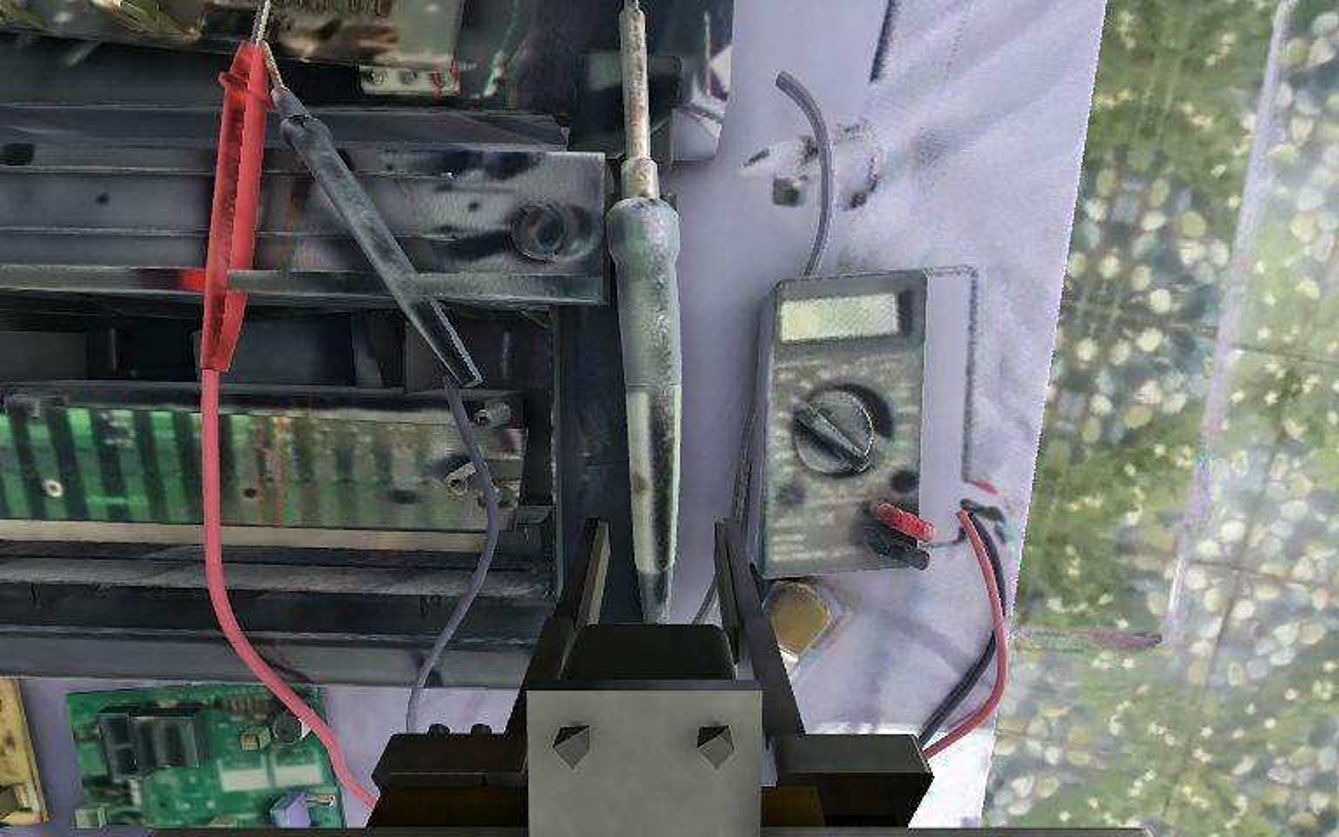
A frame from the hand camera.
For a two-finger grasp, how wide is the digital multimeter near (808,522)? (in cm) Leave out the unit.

7.2

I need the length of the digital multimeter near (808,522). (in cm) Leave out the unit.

13.2

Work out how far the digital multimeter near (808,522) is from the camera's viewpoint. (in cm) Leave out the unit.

19.2

